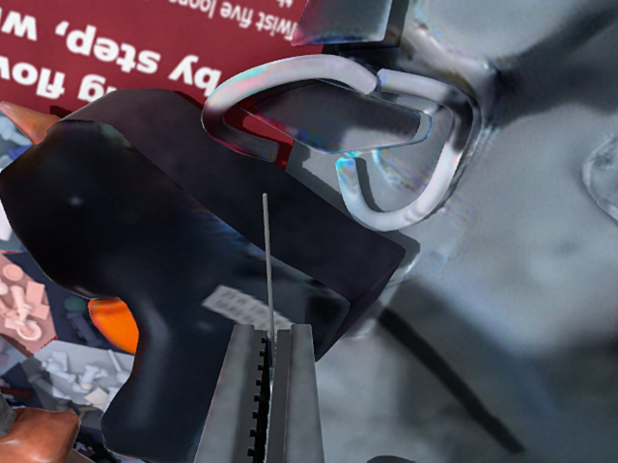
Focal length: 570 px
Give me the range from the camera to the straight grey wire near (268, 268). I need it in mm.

121 millimetres

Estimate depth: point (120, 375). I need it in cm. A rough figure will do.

21 centimetres

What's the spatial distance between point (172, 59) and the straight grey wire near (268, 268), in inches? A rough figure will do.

3 inches

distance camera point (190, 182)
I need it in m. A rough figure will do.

0.15 metres

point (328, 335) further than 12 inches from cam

nope

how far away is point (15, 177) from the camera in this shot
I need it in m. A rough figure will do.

0.15 metres

